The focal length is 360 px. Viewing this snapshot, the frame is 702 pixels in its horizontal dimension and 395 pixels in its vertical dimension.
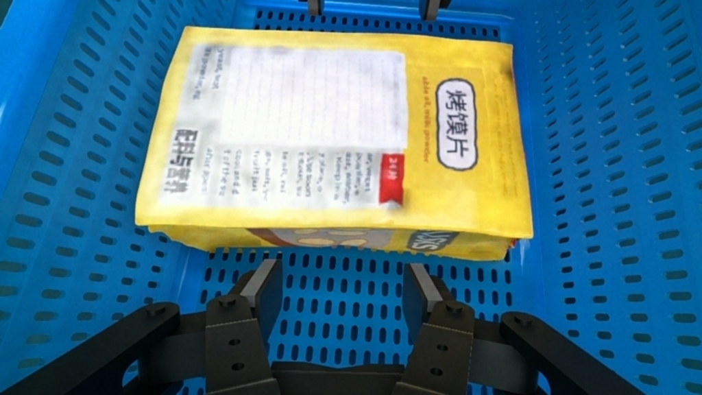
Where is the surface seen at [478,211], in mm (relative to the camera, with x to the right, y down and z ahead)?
(53, 6, 150)

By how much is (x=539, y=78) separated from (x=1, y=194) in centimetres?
25.9

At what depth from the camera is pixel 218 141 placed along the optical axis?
156mm

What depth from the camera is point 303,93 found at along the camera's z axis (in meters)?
0.16

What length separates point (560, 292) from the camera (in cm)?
18.2

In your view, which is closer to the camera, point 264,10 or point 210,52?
point 210,52

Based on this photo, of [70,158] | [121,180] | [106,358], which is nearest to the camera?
[106,358]

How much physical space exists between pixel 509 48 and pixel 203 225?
165 millimetres

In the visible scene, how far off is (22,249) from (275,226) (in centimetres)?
8.3

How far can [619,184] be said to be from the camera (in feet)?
0.53

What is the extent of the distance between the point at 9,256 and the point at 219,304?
7.2 cm

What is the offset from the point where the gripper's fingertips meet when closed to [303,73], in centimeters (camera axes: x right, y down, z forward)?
(-1.8, -9.4, 1.5)

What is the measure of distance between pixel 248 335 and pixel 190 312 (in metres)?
0.13

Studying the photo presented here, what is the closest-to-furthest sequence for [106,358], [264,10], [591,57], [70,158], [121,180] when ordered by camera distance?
1. [106,358]
2. [70,158]
3. [121,180]
4. [591,57]
5. [264,10]

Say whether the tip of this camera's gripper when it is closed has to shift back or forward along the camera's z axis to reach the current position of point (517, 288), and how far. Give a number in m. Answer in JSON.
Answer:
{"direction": "forward", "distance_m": 0.048}

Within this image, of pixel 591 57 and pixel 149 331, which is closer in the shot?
pixel 149 331

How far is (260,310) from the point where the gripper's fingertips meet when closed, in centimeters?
4.3

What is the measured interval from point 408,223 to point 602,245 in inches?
3.63

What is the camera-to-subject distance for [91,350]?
8.4 centimetres

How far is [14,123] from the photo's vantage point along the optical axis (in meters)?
0.12

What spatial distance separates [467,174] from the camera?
0.15 metres

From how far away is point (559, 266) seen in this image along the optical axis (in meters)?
0.19

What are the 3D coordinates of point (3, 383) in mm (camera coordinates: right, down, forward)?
(-110, 59, 116)

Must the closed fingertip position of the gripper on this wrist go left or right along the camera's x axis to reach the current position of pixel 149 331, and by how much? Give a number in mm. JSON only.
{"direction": "left", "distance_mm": 48}

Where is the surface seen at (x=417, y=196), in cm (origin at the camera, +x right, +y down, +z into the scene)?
(2.7, 0.0, 15.0)

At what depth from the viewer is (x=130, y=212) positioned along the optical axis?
6.47 inches

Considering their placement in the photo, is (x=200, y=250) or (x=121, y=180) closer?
(x=121, y=180)
